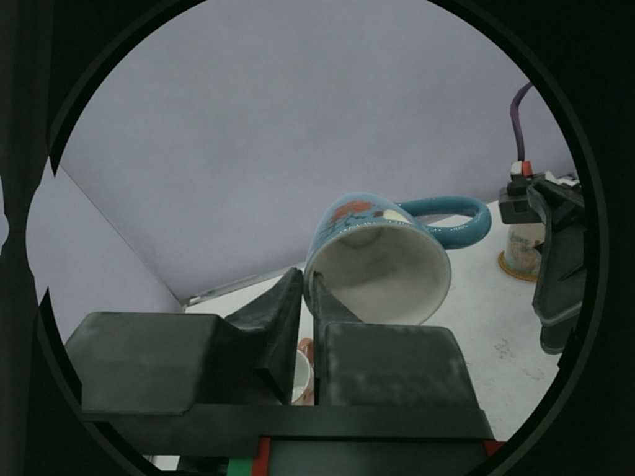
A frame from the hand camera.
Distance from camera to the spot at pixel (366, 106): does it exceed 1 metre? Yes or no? no
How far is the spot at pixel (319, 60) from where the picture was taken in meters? Close to 0.478 metres.
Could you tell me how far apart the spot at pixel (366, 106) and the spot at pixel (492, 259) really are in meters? It comes to 0.430 metres.
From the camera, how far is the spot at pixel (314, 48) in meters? Close to 0.467 metres.
